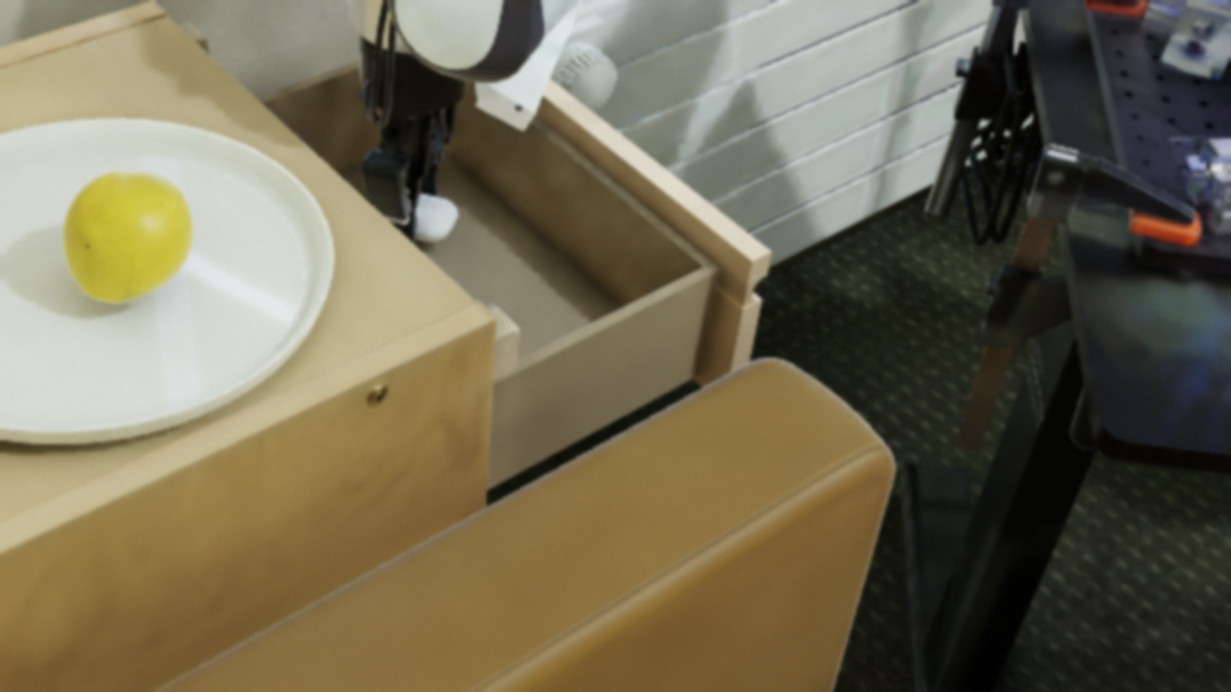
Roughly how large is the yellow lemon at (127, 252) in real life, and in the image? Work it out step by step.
True size ≈ 7.1 cm
Opposite edges: (127, 169), (127, 301)
Apparent size = 301 - 169 = 132 px
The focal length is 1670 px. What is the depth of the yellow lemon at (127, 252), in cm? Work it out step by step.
Distance from the camera = focal length · true size / apparent size = 1670 · 7.1 / 132 = 89.8 cm
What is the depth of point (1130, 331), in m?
0.979
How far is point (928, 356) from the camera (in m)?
2.019
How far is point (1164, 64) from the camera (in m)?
1.165
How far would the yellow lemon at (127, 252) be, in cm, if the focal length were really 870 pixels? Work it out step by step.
Distance from the camera = focal length · true size / apparent size = 870 · 7.1 / 132 = 46.8 cm
